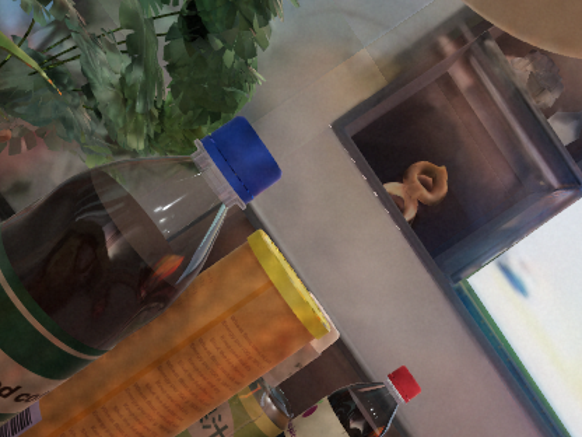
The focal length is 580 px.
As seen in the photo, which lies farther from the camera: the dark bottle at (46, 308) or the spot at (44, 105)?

The spot at (44, 105)

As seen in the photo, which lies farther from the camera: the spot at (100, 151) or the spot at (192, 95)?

The spot at (100, 151)

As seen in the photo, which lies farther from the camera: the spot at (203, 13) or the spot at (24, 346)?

The spot at (203, 13)

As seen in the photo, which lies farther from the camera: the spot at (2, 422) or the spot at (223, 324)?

The spot at (223, 324)

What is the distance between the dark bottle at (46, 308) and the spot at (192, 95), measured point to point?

1013 millimetres

